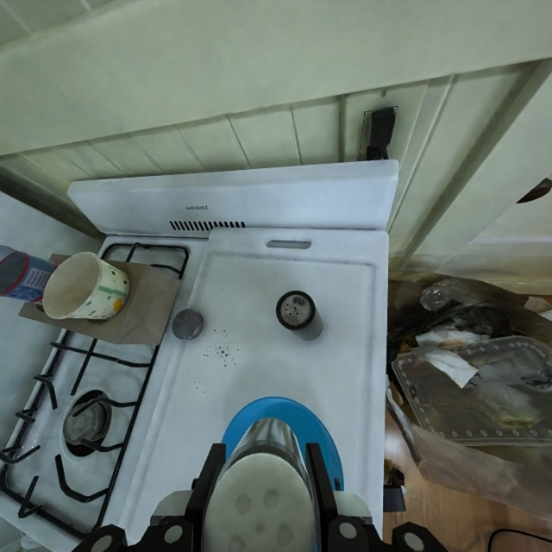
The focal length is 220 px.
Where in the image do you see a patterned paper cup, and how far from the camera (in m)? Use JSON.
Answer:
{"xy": [82, 285], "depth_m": 0.316}

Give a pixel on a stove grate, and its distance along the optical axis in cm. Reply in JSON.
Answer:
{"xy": [65, 525], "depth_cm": 31.2}

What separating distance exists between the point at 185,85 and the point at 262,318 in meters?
0.29

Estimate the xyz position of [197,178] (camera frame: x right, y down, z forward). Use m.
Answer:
(-0.128, -0.158, 0.352)

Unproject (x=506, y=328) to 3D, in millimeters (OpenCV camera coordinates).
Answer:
(398, 90, 373)

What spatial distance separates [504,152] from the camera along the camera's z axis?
25.7cm

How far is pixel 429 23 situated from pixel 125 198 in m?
0.47

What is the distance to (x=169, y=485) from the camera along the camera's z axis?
260 mm

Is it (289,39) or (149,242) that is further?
(149,242)

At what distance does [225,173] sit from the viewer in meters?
0.34

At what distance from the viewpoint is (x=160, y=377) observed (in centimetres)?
35.7

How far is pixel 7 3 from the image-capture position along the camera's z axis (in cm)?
20.4

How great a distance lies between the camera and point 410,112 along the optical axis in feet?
0.79

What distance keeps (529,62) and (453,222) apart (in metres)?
0.24

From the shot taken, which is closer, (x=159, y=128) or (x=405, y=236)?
(x=159, y=128)

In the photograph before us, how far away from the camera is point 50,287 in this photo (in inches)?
11.16

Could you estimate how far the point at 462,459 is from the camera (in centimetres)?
32.2

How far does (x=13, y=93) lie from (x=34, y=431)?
541mm

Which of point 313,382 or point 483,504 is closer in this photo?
point 313,382
